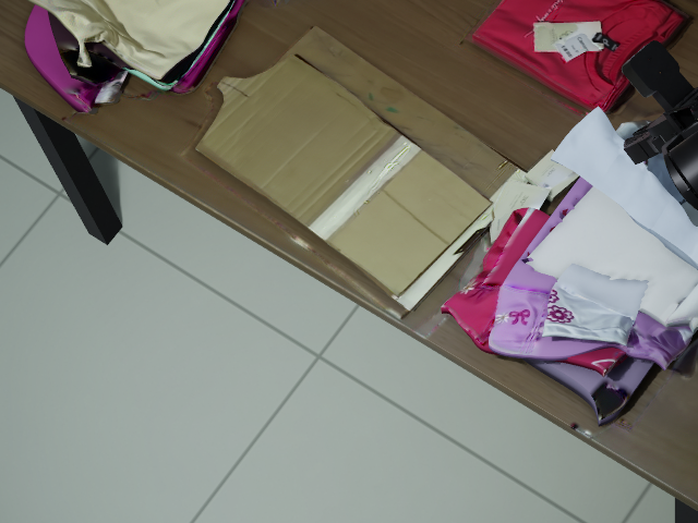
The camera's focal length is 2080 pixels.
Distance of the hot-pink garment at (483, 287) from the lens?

2.69 m

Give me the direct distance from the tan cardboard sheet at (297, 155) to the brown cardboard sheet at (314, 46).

0.18 m

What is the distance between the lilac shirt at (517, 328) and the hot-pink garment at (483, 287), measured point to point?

0.09 m

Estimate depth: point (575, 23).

2.88 m

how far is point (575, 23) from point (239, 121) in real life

0.48 m

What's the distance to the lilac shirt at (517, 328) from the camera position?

2.63 m

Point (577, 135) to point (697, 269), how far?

0.23 m

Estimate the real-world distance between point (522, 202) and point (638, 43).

0.29 m

